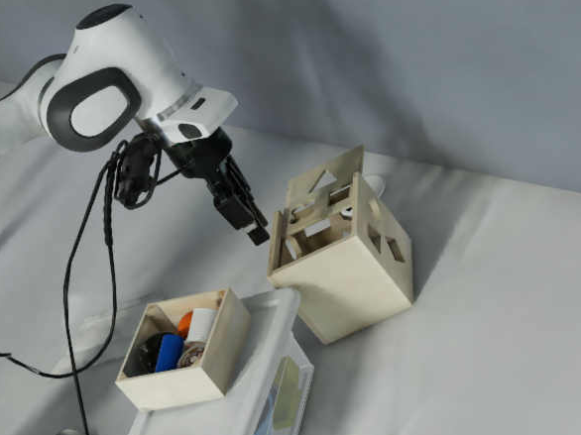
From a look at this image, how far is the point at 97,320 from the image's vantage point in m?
2.243

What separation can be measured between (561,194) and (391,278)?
0.252 m

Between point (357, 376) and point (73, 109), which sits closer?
point (73, 109)

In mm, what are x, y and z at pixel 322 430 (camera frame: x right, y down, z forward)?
(41, 270, 1714)

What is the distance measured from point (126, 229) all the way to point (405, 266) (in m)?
0.754

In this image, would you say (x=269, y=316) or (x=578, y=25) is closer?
(x=578, y=25)

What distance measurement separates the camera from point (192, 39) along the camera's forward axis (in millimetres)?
2258

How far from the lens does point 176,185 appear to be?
243.1cm

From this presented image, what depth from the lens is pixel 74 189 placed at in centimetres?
267.5

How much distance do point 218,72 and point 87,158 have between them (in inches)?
21.55

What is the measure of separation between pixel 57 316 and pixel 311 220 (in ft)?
2.283

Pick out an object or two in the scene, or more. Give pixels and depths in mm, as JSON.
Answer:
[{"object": "wooden shape sorter lid", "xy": [321, 206], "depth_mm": 1835}, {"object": "wooden box", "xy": [166, 392], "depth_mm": 1696}]

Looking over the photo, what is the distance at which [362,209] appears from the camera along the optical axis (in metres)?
1.770

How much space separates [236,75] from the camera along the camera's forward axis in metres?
2.255

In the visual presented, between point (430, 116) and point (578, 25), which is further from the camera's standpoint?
point (430, 116)

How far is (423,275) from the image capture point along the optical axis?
181.6 cm

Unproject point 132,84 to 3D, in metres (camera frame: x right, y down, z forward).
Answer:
(-0.186, -0.156, 1.586)

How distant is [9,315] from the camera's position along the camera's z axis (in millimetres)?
2452
